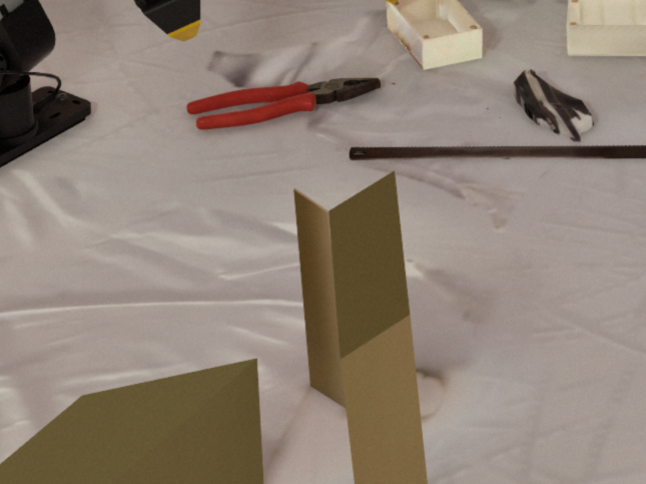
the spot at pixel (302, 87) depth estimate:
4.69 m.
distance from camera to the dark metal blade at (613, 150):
4.57 m.
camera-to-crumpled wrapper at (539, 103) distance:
4.66 m.
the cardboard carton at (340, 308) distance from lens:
3.91 m.
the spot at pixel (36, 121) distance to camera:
4.62 m.
